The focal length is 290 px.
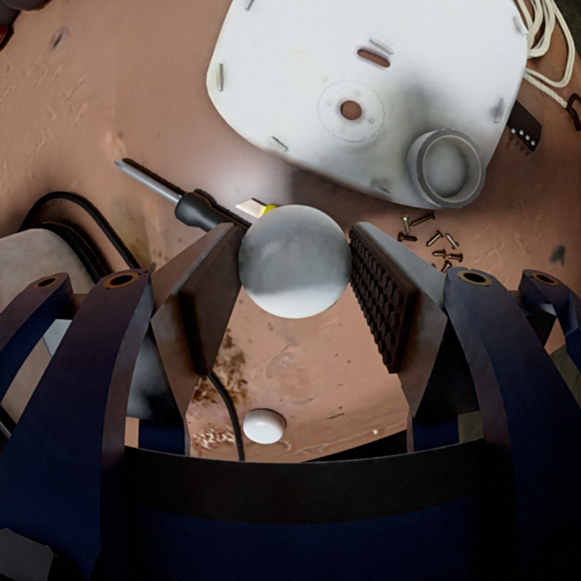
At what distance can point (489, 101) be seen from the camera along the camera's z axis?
4.87 inches

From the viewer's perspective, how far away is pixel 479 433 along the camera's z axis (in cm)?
121.6

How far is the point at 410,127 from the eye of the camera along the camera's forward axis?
0.464 ft

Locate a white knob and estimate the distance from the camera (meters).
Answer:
(283, 279), 0.089 meters

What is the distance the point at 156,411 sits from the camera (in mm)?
45

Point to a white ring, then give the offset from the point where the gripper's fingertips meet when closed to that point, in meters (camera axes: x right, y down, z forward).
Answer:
[468,143], offset (0.098, -0.068, 0.024)

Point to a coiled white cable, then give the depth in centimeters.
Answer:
(525,75), 11.4 centimeters

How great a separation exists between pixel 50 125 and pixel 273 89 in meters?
0.192

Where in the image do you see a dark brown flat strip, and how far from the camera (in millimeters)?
(532, 135), 133 millimeters

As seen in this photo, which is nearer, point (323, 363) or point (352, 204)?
point (352, 204)

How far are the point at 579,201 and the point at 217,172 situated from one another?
291 millimetres

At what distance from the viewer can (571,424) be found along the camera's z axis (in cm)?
1.3

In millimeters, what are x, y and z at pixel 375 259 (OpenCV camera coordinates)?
(21, -8, 68)

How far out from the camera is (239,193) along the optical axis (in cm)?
17.4

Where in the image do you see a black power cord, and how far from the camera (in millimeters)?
[101,223], 181 millimeters

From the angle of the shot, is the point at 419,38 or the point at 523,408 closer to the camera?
the point at 523,408

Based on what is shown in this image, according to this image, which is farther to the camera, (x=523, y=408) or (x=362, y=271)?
(x=362, y=271)

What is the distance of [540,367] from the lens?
19 millimetres

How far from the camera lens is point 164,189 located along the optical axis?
0.535ft

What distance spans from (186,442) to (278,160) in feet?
0.527

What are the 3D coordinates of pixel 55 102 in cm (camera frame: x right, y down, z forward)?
(-19.4, -15.5, 14.4)

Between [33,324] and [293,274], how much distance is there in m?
0.071
